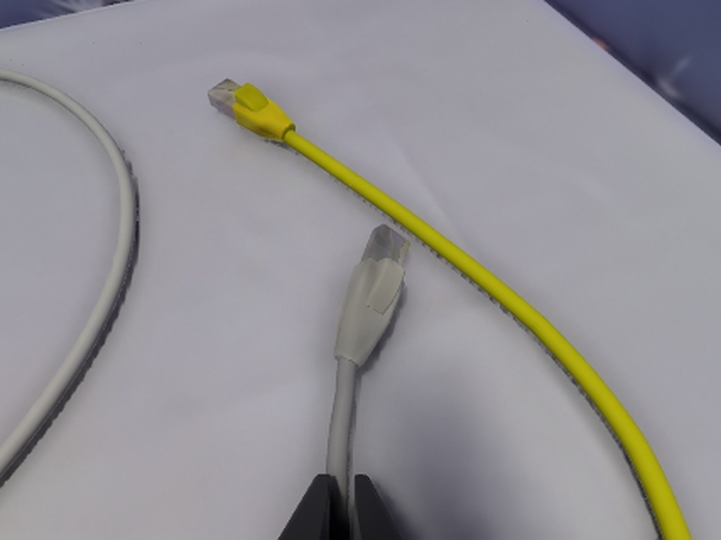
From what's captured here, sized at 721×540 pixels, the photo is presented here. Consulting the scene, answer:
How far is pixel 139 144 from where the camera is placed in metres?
0.160

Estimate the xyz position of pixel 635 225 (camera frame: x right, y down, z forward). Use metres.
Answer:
(0.096, -0.016, 0.148)

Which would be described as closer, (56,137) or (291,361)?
(291,361)

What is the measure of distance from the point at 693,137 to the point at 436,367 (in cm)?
14.7

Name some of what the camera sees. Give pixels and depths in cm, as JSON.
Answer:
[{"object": "light gray cable plug", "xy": [384, 252], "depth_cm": 12.5}, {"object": "yellow network cable", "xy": [556, 343], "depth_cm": 11.9}, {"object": "gray network cable", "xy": [338, 476], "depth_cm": 9.9}, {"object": "yellow cable plug", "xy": [235, 100], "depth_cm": 16.0}]

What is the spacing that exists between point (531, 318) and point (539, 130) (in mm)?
88

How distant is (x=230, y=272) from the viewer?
0.436 feet

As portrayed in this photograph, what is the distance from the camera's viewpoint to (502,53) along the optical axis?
7.68 inches

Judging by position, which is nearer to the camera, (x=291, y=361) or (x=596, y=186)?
(x=291, y=361)

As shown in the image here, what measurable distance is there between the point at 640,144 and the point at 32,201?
9.11 inches

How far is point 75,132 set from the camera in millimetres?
162

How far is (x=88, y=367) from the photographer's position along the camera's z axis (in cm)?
11.6

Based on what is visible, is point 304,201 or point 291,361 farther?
point 304,201

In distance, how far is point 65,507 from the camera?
0.325 feet

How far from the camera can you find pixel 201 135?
16.3 cm

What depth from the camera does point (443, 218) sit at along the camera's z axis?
14.7 centimetres

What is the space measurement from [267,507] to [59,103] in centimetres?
17.5

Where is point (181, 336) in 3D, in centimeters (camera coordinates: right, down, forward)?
(-5.4, 2.0, 12.2)
